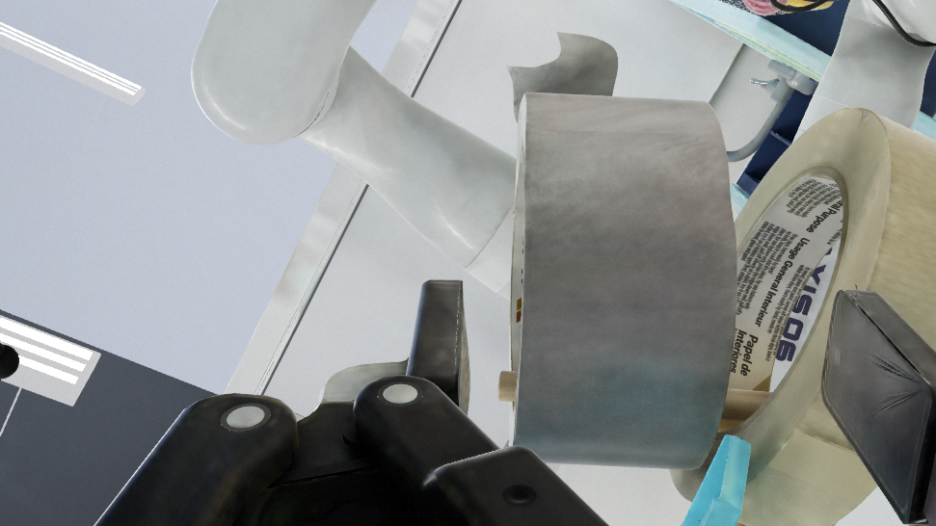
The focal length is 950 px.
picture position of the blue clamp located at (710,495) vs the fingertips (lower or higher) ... lower
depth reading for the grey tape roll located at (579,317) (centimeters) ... 21.6
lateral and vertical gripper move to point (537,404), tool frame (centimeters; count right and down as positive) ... -1.5, 4.1
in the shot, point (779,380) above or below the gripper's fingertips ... below
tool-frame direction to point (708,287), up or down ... down
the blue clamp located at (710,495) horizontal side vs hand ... right
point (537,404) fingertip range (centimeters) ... 6.1
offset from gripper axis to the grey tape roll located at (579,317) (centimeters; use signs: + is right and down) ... -0.5, 1.9
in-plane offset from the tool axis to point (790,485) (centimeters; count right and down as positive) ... 4.3, 5.6
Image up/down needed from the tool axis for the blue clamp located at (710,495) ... down
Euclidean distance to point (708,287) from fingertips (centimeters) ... 5.1
